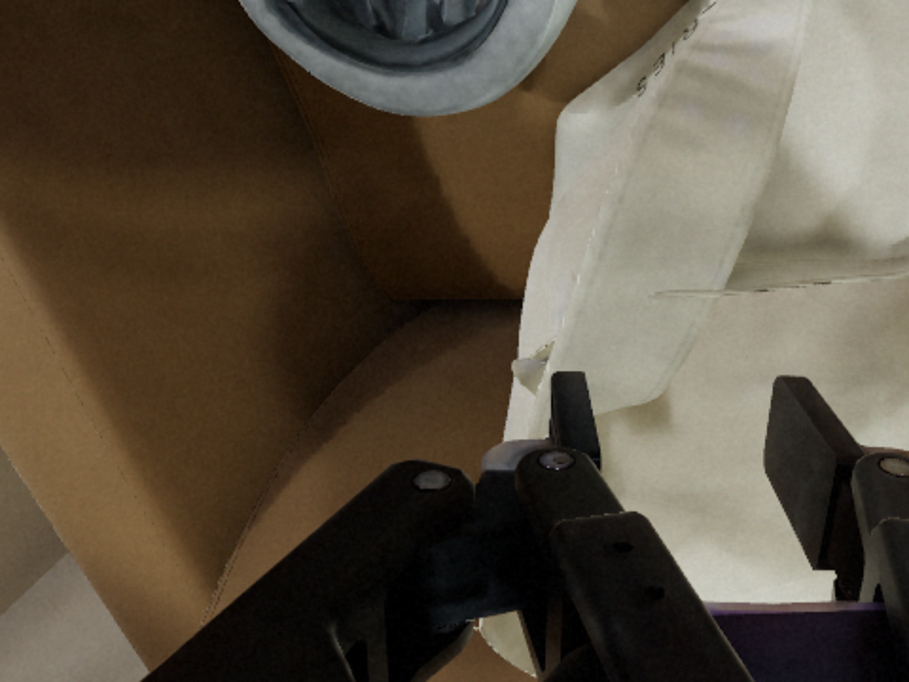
The side offset from the fingertips to the surface at (745, 597) works out to 0.056m right.
The Euclidean distance from the gripper fingertips to the surface at (864, 296) is 0.370m.
The surface at (745, 597) lies ahead of the gripper tips, along the gripper axis, by 0.132m.
